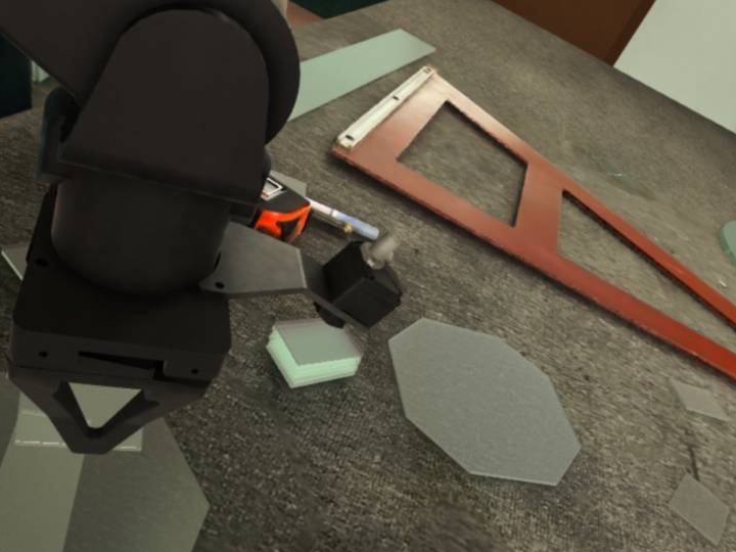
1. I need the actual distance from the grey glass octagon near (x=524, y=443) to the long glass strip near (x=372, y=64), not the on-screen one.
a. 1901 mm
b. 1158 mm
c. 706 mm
c.
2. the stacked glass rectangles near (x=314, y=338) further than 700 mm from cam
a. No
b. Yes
a.
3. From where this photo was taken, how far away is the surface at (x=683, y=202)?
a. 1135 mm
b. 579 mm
a.
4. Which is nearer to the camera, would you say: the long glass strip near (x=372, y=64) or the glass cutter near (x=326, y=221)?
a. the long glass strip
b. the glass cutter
b.
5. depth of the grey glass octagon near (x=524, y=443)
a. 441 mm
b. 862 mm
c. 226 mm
a.
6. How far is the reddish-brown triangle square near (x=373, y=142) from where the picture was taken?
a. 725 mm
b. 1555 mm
a.
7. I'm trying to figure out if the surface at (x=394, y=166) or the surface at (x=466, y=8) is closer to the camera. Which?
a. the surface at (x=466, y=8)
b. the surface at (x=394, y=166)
b.
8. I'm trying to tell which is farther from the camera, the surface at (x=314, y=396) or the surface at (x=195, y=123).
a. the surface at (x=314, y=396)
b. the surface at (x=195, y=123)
a.
